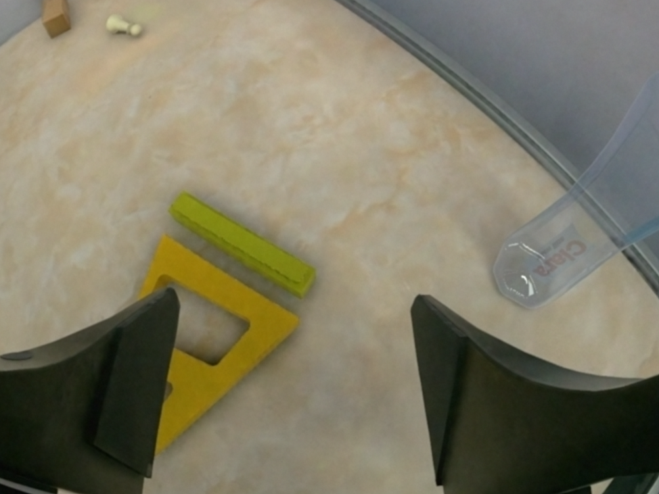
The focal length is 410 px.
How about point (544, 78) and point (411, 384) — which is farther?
point (544, 78)

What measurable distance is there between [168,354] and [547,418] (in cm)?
12.0

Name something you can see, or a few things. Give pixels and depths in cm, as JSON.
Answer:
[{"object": "long wooden block", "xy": [57, 14], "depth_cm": 32.2}]

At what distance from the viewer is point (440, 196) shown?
0.275m

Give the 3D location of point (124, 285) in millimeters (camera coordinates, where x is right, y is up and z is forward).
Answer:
(-134, -25, 246)

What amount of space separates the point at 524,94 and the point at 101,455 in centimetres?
40.0

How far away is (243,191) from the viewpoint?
0.895 ft

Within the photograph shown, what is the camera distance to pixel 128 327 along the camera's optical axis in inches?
3.99

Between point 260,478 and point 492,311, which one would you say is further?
point 492,311

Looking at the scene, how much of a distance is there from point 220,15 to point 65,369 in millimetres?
373

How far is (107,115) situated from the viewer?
299 mm

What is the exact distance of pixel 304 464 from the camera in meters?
0.210

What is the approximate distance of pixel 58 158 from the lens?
28.3 centimetres

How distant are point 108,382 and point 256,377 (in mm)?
147

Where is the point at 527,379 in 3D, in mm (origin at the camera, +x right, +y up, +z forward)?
(40, -27, 73)

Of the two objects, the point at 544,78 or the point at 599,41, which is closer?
the point at 599,41

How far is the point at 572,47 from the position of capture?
26.3cm

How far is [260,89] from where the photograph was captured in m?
0.308
